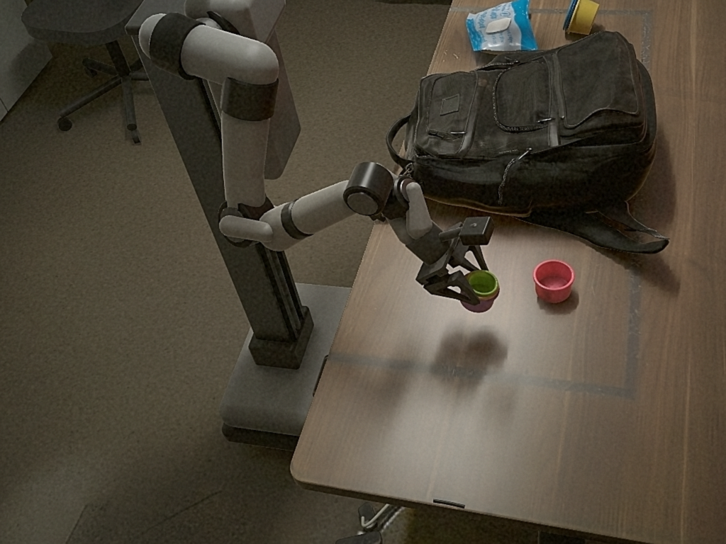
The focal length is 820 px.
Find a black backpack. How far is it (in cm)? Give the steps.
Location: (512, 137)
Edges: (400, 166), (657, 139)
Size in pixels = √((657 − 400)² + (166 − 139)²) = 258 px
Physical size ≈ 44.7 cm
Depth = focal length × physical size ÷ size in pixels = 820 × 44.7 ÷ 258 = 142.1 cm
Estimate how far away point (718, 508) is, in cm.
111.5
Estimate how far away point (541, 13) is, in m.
1.946
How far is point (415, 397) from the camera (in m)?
1.303
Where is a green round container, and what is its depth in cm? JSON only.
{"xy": [485, 278], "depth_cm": 132.4}
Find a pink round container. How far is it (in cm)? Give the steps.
Location: (553, 278)
Edges: (554, 260), (554, 302)
Size in pixels = 302 − 260 = 42 px
Physical size ≈ 7.3 cm
Depth = focal length × physical size ÷ size in pixels = 820 × 7.3 ÷ 42 = 142.5 cm
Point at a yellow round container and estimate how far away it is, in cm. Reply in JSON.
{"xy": [586, 18], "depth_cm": 181.2}
